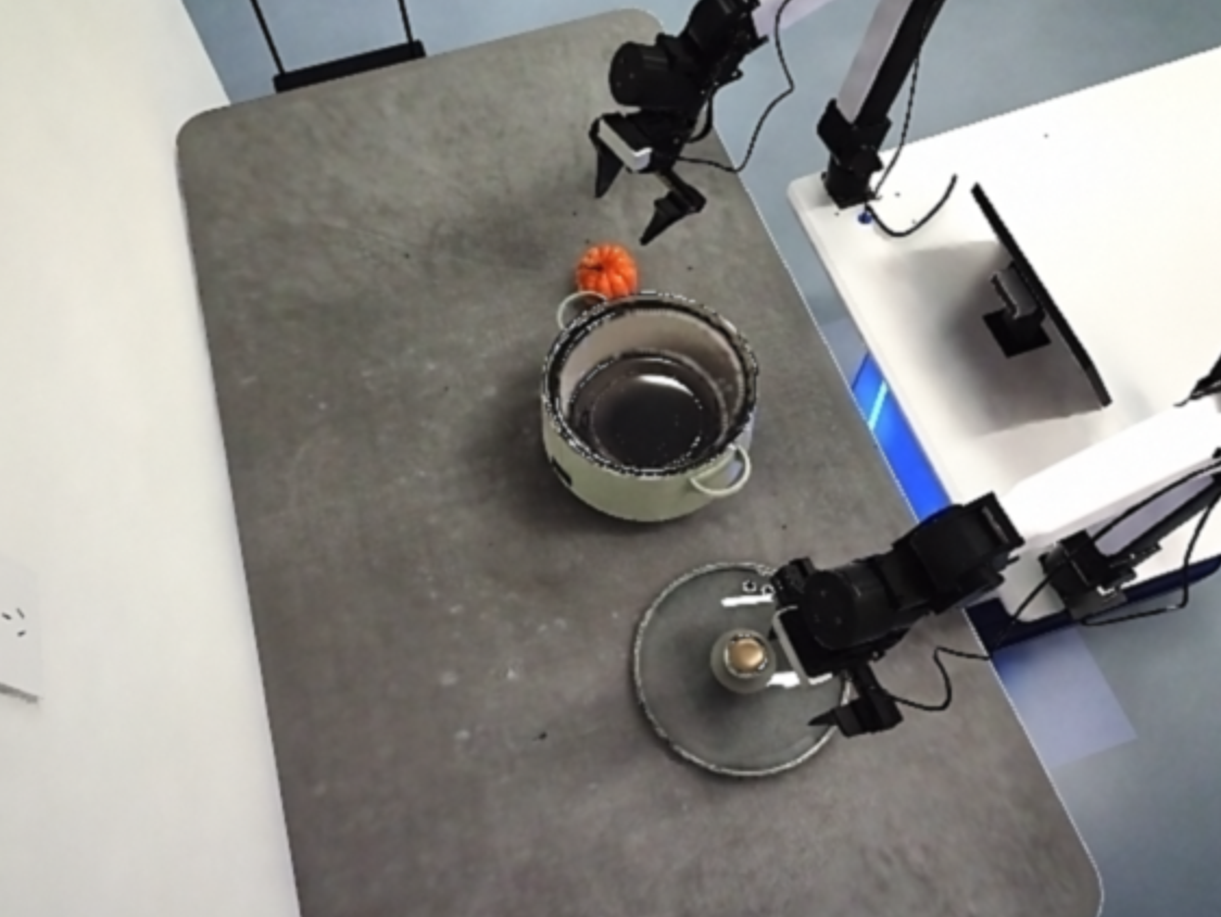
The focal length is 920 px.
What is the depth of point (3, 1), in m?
0.866
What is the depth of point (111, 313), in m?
0.905
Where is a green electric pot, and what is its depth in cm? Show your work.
Position in the image: (648, 450)
Edge pixels: (646, 521), (653, 293)
Apparent span = sqrt((653 - 646)^2 + (521 - 293)^2) = 228 px
Actual span: about 26.5 cm
Distance = focal length * actual span / apparent span = 920 * 26.5 / 228 = 106.9 cm
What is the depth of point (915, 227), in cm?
123.9
